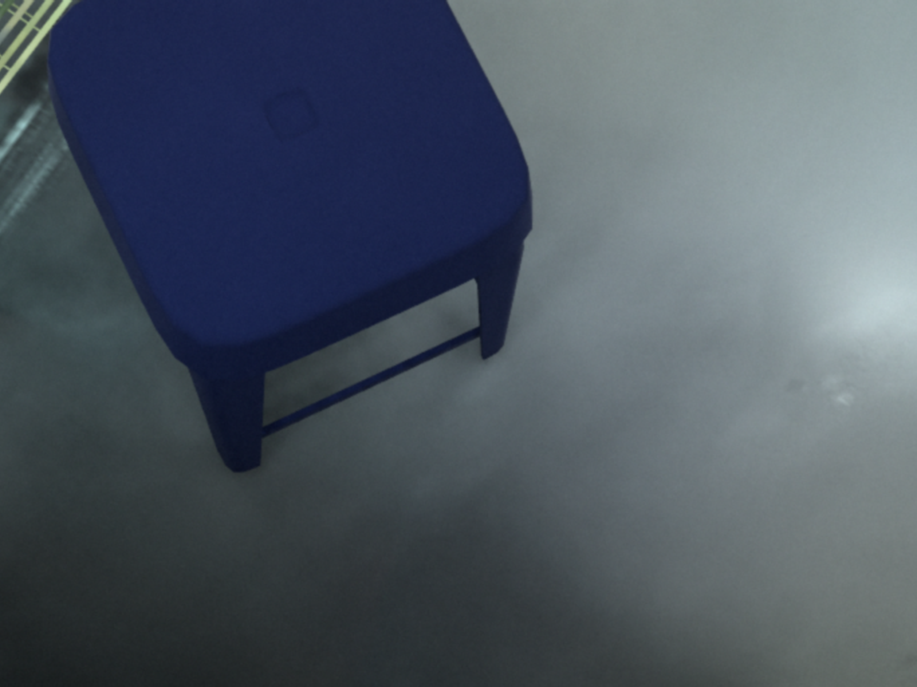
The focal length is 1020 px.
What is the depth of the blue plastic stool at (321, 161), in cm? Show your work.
Real size ≈ 32.4 cm
Endpoints: (120, 256), (489, 83)
Size in the image = √((489 − 120)² + (256 − 83)²) = 408 px
Distance from the camera = focal length × real size / size in the image = 1020 × 32.4 / 408 = 81.0 cm
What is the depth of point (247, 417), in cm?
98.7
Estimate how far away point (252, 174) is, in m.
0.80
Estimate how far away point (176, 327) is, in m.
0.78
